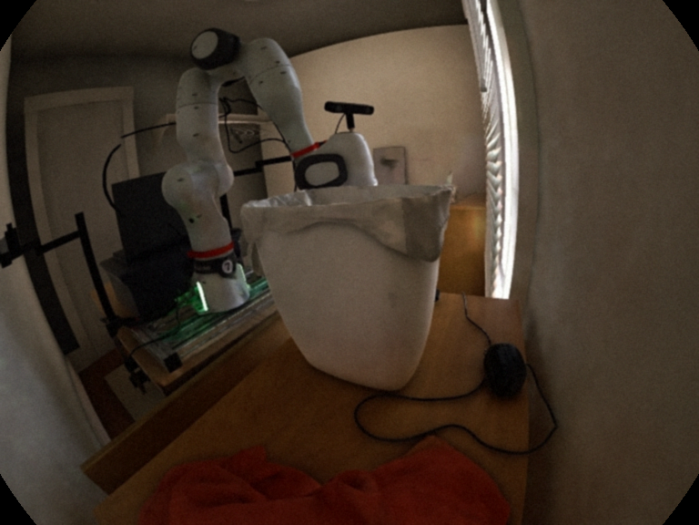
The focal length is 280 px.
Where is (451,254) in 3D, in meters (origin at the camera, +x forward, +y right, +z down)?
(1.882, 0.717, -0.054)

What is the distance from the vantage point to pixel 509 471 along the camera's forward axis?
0.772ft

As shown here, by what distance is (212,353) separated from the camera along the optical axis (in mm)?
585

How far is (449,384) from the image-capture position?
0.40 meters

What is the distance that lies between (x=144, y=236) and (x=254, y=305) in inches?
17.73

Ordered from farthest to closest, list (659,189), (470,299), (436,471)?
1. (470,299)
2. (436,471)
3. (659,189)

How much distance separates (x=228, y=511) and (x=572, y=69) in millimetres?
607

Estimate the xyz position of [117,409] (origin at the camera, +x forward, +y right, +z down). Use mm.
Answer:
(1127, -1402, 890)

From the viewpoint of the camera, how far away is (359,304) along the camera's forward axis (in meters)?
0.33

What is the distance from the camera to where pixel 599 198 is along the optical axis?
0.764ft

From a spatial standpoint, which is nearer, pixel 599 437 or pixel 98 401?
pixel 599 437

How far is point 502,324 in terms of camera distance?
52.7 centimetres

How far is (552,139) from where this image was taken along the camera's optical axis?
397mm

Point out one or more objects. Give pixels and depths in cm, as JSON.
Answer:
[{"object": "white waste bin", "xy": [332, 280], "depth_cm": 32.5}, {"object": "waste bin bag", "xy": [390, 220], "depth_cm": 26.2}]

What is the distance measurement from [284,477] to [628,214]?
0.44 meters

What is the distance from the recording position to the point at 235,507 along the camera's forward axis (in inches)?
5.54

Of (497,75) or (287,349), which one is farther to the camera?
(497,75)

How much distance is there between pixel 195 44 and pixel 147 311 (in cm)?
73.2
